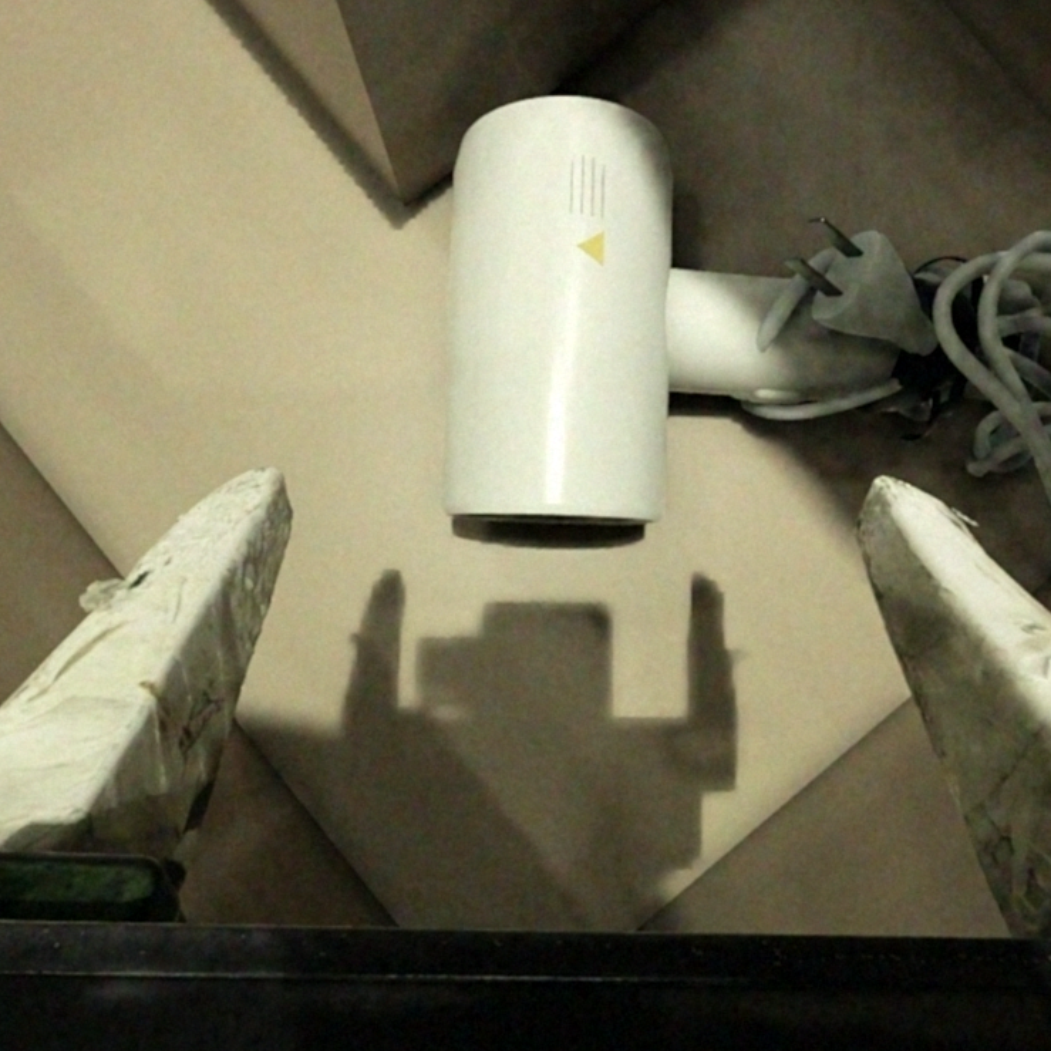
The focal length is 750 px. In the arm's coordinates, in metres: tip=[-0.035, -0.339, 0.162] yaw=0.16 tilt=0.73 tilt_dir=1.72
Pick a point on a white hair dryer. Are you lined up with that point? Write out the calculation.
White hair dryer: at (555, 179)
Spot straight below the gripper: (556, 512)
Gap right in the image ≈ -0.001 m
Gap up in the image ≈ 0.092 m
Image right, in the arm's axes = (cos(yaw), sin(yaw)) = (cos(0.16), sin(0.16)) = (0.987, 0.159)
Image up, in the arm's axes = (-sin(yaw), cos(yaw)) = (-0.159, 0.987)
Move = gap right × image right + gap up × image up = -0.001 × (0.987, 0.159) + 0.092 × (-0.159, 0.987) = (-0.016, 0.091) m
Goal = tip + move = (-0.035, -0.339) + (-0.016, 0.091) = (-0.051, -0.248) m
Length of the move = √((-0.016)² + 0.091²) = 0.092 m
Lined up (within 0.02 m)? 0.092 ≥ 0.02, so no
